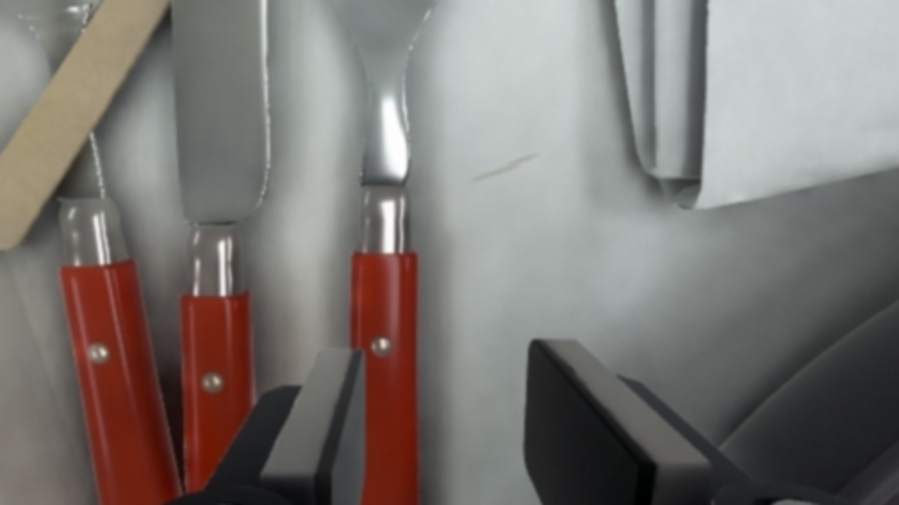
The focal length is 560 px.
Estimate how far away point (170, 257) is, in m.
0.128
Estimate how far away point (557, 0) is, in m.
0.113
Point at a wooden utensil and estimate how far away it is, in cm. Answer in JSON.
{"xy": [88, 86], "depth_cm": 11.1}
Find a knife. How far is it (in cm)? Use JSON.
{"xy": [225, 102], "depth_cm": 11.1}
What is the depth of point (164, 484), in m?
0.133
